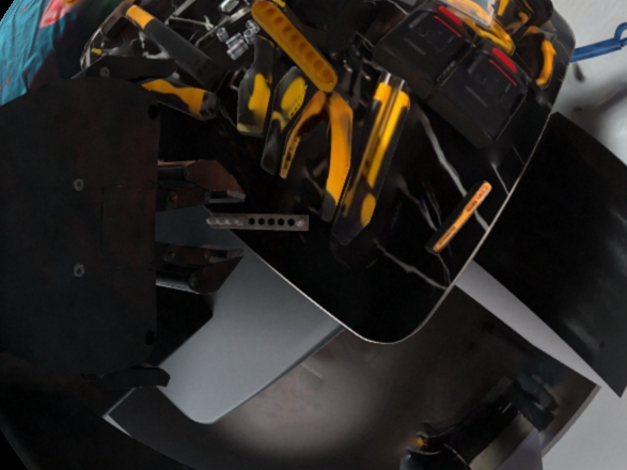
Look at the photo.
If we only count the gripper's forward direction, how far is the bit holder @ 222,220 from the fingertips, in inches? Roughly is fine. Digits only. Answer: 1
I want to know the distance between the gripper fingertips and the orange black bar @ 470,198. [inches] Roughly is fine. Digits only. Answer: 7
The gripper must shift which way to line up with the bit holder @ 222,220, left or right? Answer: left
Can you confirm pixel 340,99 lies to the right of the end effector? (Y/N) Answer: Y
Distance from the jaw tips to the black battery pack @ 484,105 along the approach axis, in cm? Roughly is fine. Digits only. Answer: 5
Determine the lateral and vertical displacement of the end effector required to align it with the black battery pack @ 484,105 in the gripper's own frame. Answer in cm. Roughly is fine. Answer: 19 to the right and 10 up
